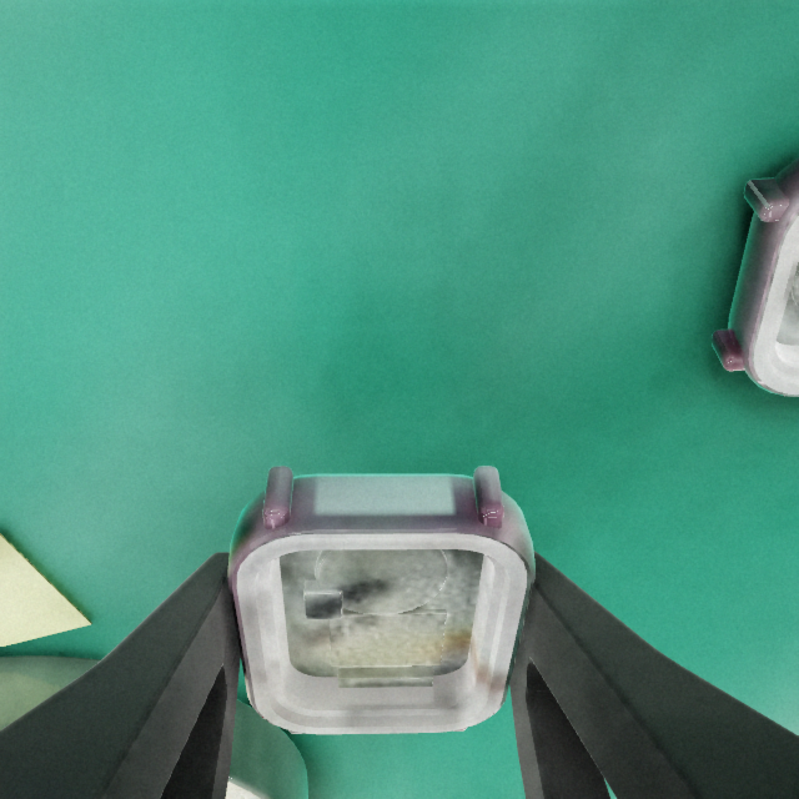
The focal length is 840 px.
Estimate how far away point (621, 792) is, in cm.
7.1
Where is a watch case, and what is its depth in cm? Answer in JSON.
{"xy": [337, 614], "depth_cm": 10.6}
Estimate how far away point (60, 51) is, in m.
0.10
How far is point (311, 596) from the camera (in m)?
0.10
